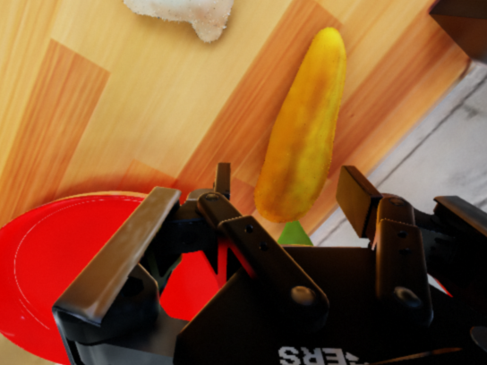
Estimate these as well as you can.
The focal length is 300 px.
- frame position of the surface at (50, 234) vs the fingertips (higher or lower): lower
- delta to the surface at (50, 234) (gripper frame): left by 15cm; down by 5cm; forward by 1cm
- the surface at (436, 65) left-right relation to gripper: right
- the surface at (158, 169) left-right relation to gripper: left
